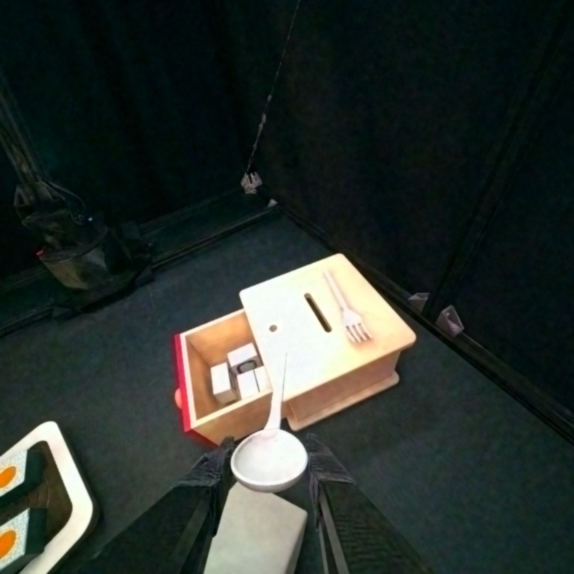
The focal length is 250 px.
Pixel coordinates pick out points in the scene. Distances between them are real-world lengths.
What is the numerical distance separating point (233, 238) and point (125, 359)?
32.4cm

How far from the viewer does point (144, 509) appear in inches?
10.79

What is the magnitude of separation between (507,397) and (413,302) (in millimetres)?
150

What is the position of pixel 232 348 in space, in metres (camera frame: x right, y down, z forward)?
(-0.077, 0.087, 0.358)

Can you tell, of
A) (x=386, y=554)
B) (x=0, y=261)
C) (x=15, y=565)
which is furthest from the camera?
(x=0, y=261)

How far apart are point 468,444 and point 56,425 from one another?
48.5cm

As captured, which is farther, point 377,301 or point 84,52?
point 84,52

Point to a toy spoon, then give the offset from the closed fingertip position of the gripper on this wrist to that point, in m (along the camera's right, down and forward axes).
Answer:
[277, 463], offset (0.002, 0.004, -0.008)

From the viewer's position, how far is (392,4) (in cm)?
23.6

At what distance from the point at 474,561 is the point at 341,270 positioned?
29.3 centimetres

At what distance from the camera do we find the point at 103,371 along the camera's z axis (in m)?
0.397

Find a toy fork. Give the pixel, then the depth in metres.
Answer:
(351,317), 0.268 metres

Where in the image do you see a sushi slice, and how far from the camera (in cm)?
[25, 465], 26.9 cm

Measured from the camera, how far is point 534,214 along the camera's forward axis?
21.9 centimetres

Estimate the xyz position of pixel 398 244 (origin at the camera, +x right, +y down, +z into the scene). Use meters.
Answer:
(0.166, -0.063, 0.375)

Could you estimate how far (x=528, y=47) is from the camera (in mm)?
178

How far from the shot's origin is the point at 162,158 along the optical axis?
59.6 cm

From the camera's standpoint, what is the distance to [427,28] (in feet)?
0.729

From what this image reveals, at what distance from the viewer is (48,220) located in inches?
17.01

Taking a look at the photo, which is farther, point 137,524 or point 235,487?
point 235,487
